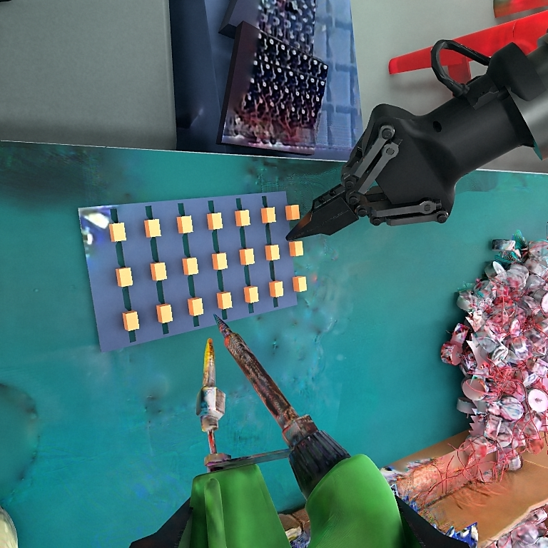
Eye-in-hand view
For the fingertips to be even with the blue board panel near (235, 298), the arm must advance 212 mm.
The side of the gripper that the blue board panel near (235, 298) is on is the left.
